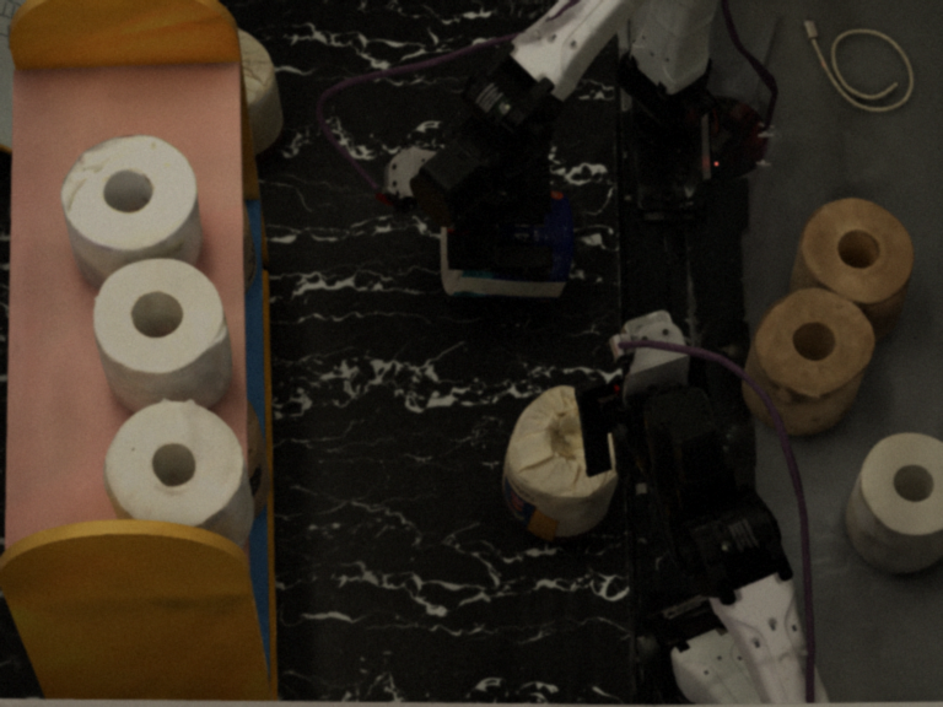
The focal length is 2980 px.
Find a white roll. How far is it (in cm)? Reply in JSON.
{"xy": [113, 197], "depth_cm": 251.6}
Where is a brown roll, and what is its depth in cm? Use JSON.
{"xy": [836, 235], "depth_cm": 292.1}
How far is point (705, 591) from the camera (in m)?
2.450
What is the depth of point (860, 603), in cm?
286.7
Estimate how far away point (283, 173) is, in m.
3.062
